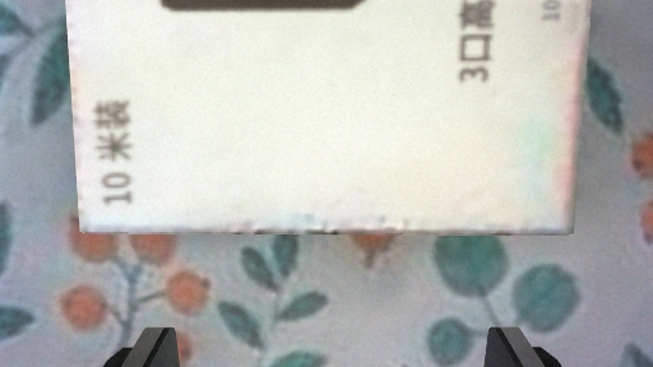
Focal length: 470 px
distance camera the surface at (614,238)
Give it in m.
Depth: 0.207 m.
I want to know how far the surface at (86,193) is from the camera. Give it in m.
Maybe 0.156 m.
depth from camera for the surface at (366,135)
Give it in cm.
Its depth is about 15.3 cm.
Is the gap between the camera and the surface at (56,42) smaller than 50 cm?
Yes.
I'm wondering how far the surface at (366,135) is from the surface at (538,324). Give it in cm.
That's roughly 12.9 cm.
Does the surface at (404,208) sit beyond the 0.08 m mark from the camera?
Yes.
